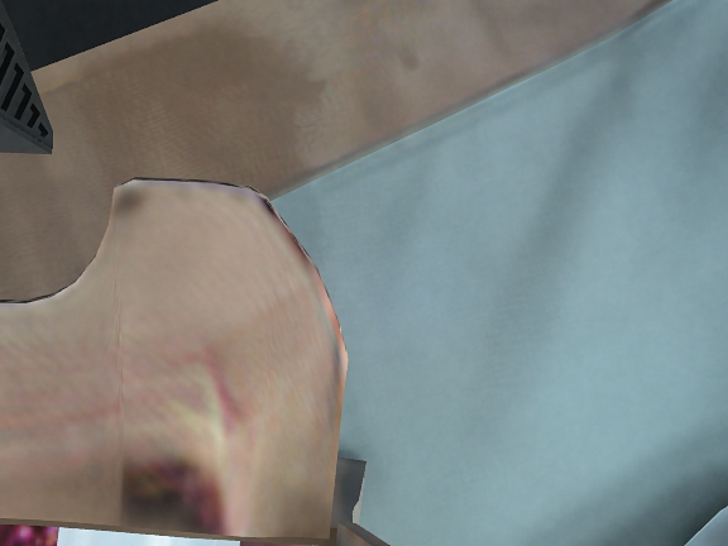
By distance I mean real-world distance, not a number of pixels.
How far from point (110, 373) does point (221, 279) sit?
0.022 metres

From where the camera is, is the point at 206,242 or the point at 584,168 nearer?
the point at 206,242

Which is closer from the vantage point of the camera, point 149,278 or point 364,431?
point 149,278

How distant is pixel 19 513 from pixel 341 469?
0.118 meters

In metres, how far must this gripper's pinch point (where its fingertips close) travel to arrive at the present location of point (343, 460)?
0.117

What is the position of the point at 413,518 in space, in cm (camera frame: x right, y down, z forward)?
(1.5, 7.2, 29.7)

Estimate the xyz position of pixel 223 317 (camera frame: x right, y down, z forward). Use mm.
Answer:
(-20, 6, 146)

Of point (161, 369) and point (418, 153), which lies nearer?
point (161, 369)

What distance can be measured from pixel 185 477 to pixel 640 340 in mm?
185

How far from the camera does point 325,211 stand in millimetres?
305

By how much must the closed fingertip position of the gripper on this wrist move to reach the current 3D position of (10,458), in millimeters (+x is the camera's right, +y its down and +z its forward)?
(20, 10, -46)

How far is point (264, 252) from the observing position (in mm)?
142

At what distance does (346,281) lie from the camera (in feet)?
0.995

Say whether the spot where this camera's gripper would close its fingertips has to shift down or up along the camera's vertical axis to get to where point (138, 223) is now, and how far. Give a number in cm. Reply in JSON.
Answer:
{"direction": "up", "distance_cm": 2.4}

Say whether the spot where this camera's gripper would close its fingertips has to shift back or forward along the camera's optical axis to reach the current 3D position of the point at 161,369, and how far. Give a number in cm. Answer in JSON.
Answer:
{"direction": "back", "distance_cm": 5.1}

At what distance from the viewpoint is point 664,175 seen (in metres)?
0.309

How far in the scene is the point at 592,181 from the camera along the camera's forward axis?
308 mm

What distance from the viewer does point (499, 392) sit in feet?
0.987

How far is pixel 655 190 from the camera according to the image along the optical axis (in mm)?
308

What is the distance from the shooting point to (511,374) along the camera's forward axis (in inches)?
11.87

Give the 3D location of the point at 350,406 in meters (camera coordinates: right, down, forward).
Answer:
(-0.004, 0.039, 0.300)

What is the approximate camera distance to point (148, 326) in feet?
0.480

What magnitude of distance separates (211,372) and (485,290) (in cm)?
16.6

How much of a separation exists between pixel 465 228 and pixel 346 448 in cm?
7.4

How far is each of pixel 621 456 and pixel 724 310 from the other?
0.054 m
